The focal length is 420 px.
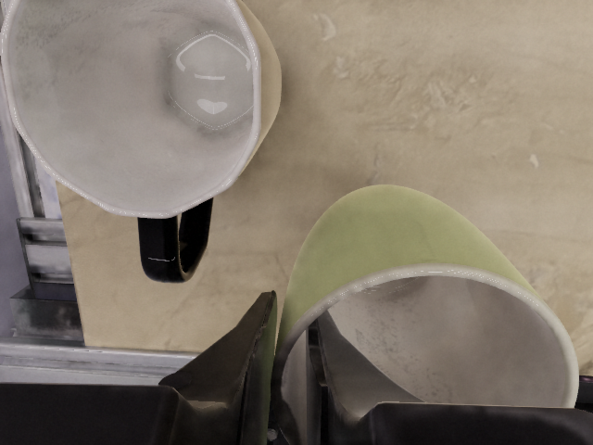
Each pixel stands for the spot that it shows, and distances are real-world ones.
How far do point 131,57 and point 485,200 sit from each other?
0.206 m

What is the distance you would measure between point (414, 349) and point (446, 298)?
27 millimetres

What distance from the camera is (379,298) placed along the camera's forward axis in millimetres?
211

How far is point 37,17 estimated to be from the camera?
13.5 centimetres

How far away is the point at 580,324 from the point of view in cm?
27.1

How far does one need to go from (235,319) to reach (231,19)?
185mm

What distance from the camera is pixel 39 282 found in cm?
30.9

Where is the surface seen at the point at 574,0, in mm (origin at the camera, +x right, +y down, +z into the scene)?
(139, -111, 212)

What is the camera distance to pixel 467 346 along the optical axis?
166 mm

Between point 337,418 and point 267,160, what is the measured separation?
199 millimetres

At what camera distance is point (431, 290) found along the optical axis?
19.9 cm

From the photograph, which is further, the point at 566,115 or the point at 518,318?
the point at 566,115

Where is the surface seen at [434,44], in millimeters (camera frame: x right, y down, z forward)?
(73, -94, 224)

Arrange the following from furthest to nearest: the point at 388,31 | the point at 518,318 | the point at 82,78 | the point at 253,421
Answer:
the point at 388,31 > the point at 82,78 > the point at 518,318 > the point at 253,421

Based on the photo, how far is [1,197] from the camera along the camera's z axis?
31.2cm

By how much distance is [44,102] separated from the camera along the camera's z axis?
0.149 metres

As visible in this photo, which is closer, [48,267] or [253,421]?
[253,421]
